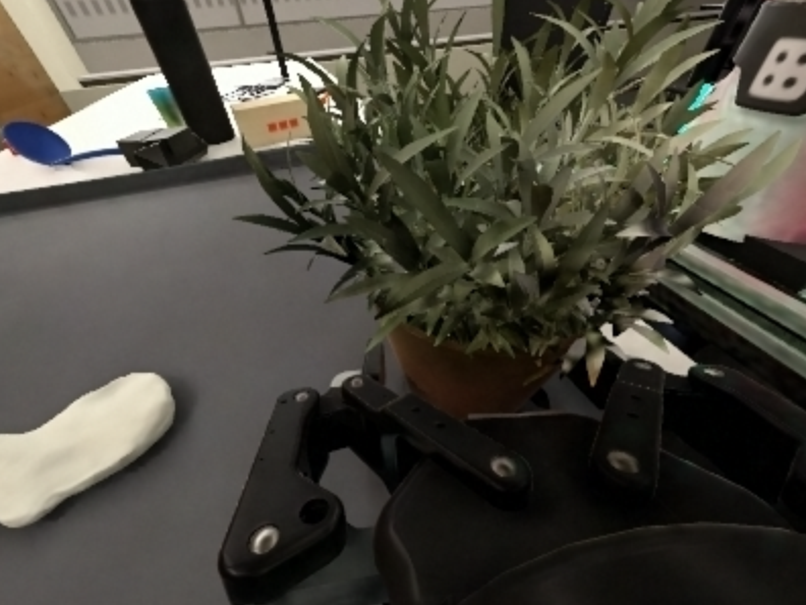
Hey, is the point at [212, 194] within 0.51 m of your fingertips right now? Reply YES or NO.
YES.
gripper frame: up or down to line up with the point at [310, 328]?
Down.
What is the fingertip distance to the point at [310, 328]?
Approx. 0.103 m.
